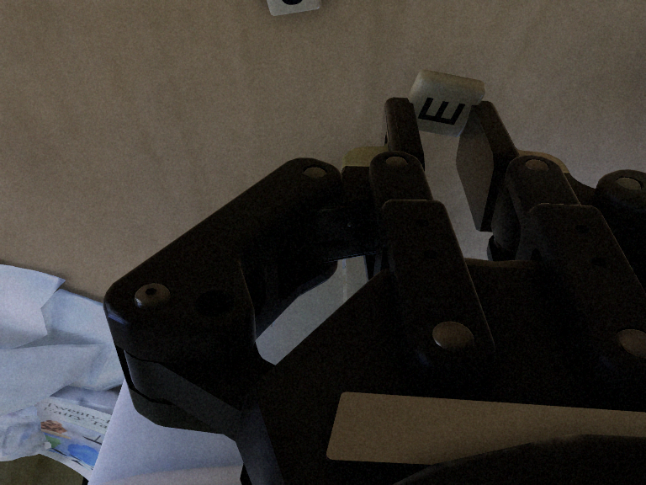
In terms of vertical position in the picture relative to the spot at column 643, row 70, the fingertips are further down.
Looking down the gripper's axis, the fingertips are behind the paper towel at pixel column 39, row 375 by 15 cm.
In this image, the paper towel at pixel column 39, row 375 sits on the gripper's left.
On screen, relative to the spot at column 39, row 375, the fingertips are higher.
